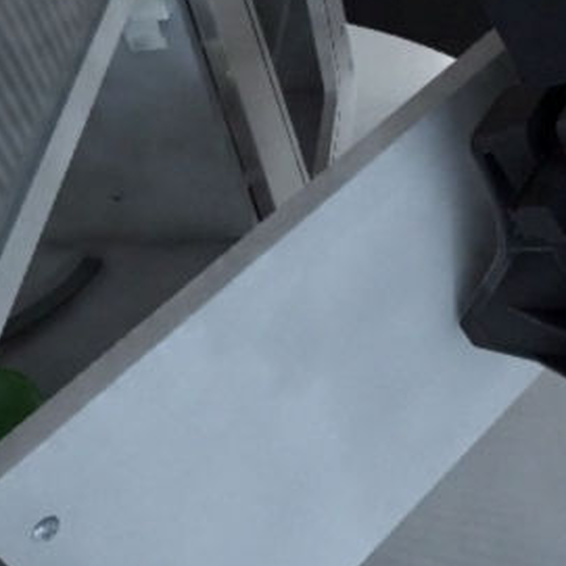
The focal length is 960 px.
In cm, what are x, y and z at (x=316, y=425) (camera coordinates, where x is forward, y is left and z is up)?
(29.4, -1.0, -4.3)

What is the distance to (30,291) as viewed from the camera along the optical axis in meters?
0.488

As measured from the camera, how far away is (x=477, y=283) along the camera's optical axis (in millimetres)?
325

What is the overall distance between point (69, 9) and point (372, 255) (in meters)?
0.109

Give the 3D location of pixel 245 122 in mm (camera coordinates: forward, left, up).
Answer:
(426, 17, 72)

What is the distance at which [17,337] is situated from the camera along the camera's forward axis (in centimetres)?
46.9

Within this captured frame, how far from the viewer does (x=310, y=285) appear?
10.07 inches

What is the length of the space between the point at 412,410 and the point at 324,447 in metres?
0.046

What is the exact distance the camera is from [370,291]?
279mm

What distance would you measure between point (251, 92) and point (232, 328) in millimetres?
214

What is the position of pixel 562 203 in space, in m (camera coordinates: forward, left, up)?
(0.199, -0.058, 0.016)

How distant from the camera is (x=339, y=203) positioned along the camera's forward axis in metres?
0.247

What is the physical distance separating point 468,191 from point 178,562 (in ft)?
0.457

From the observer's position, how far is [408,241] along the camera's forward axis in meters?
0.280

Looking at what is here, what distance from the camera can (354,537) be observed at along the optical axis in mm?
353

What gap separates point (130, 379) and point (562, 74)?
118 millimetres

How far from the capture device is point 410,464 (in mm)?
358
